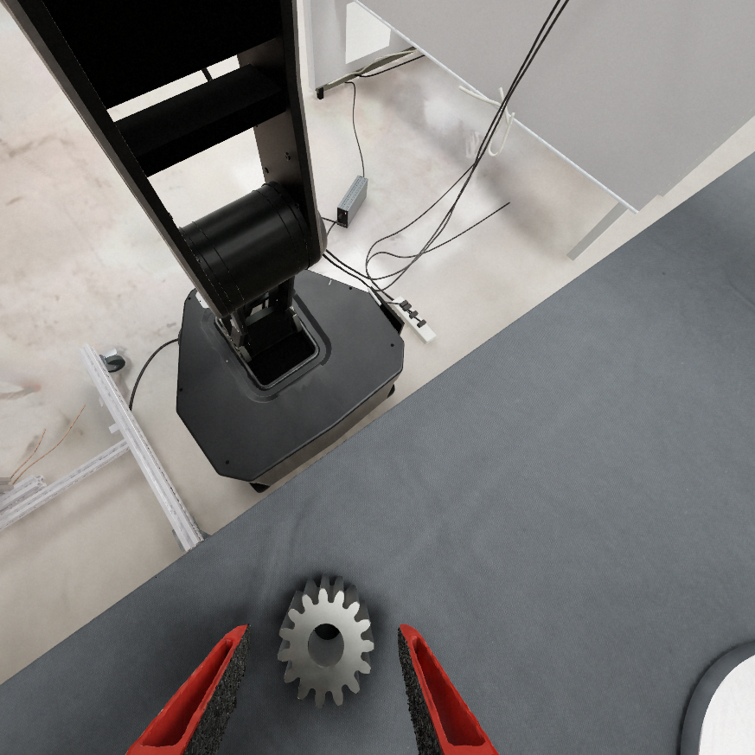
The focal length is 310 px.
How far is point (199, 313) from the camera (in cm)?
91.7
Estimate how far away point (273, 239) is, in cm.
40.0
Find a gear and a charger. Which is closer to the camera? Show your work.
Gear: pixel (350, 658), depth ≈ 13.4 cm
Charger: pixel (355, 195), depth ≈ 136.6 cm
Depths: 13.4 < 136.6
Closer: gear
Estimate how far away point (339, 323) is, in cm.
89.5
